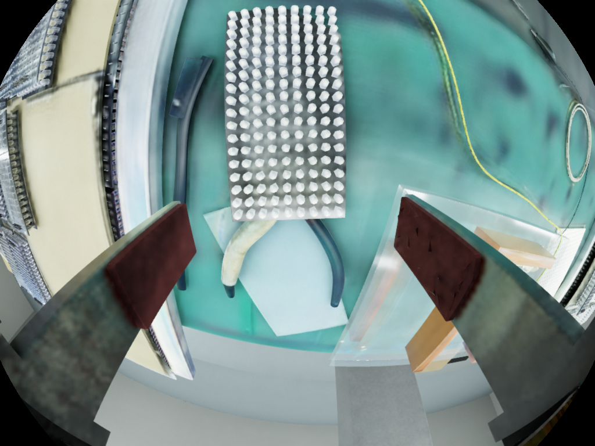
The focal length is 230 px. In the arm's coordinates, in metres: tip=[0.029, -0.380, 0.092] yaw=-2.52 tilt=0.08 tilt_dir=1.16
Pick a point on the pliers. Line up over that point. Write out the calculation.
Pliers: at (248, 234)
Going straight down, the gripper lands at: (298, 189)
Gap right in the image ≈ -0.031 m
Gap up in the image ≈ -0.032 m
Image right, in the arm's axes = (cos(yaw), sin(yaw)) = (cos(-2.52), sin(-2.52)) = (-0.813, -0.582)
Image up, in the arm's axes = (-sin(yaw), cos(yaw)) = (0.582, -0.813)
Move = gap right · image right + gap up · image up = -0.031 · (-0.813, -0.582) + (-0.032) · (0.582, -0.813) = (0.007, 0.044) m
New position = tip + move = (0.029, -0.380) + (0.007, 0.044) = (0.036, -0.336) m
Distance to move = √(0.007² + 0.044²) = 0.045 m
Lined up already (within 0.02 m)? 0.045 ≥ 0.02, so no
